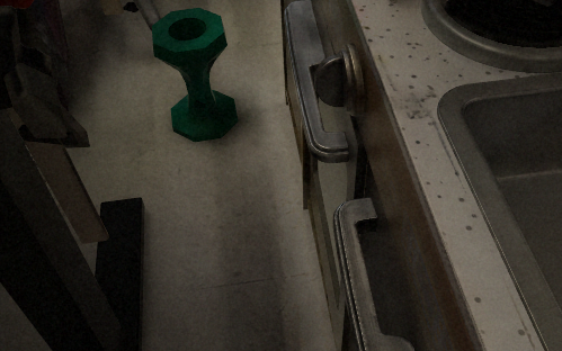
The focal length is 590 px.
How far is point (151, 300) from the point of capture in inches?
36.46

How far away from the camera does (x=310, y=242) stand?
98.5 centimetres

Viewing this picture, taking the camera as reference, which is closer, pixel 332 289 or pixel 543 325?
pixel 543 325

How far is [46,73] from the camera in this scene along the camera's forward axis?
28.0cm

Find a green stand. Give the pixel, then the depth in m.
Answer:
[193, 119], 1.151 m

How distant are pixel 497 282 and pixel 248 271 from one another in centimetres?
69.7

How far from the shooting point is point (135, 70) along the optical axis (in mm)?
1301

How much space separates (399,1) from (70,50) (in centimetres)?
109.3

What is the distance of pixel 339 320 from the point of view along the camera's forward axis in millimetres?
749

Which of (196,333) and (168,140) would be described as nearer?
(196,333)

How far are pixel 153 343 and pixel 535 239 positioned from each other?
64.6cm

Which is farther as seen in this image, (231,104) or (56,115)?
(231,104)

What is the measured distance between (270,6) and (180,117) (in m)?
0.444

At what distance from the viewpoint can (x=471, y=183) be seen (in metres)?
0.319

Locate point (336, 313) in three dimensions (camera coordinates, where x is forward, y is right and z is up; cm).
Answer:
(78.1, 7.2, -18.1)

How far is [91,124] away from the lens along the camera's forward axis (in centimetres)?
119.3

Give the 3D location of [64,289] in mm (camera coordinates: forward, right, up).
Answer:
(598, -217, -115)

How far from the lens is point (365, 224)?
47.4 cm
